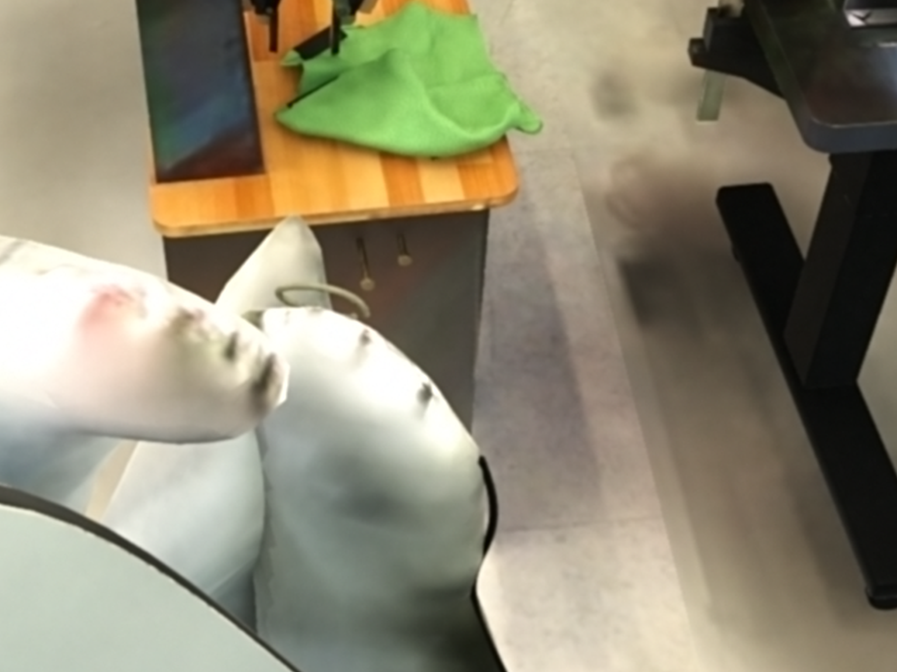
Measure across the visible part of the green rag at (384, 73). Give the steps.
True span ≈ 20.0 cm
Edge pixels: (283, 59), (513, 91)
Apparent span = sqrt((513 - 283)^2 + (91 - 59)^2) = 232 px
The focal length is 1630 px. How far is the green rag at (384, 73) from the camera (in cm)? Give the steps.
Distance from the camera = focal length * true span / apparent span = 1630 * 20.0 / 232 = 140.5 cm
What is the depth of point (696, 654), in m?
1.668
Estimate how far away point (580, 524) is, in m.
1.777
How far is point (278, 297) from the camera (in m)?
0.642
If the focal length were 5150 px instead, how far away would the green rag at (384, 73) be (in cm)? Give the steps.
Distance from the camera = focal length * true span / apparent span = 5150 * 20.0 / 232 = 444.0 cm
